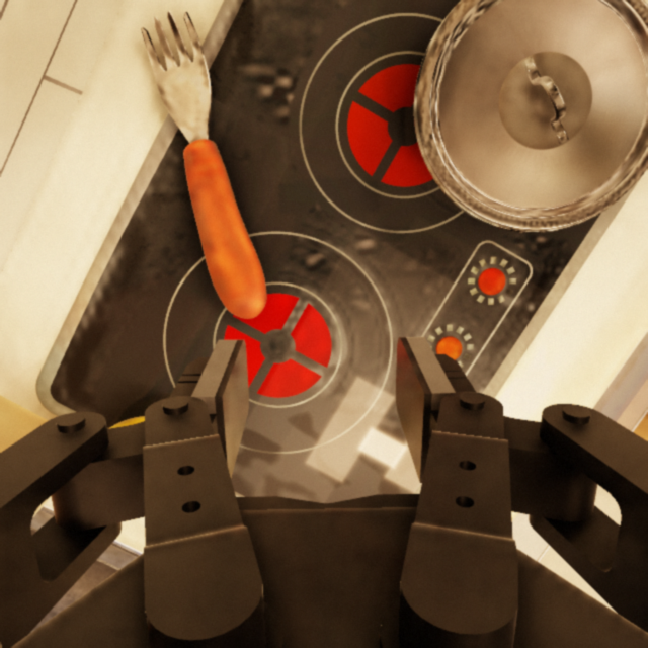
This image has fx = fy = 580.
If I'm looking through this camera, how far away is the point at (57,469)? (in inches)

3.8 in

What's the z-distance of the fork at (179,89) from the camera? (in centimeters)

24.9 cm

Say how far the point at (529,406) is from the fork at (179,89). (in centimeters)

21.8 cm

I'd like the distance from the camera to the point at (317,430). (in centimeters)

28.4 cm

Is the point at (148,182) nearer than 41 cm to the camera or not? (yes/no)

yes

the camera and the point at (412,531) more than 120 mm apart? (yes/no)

no

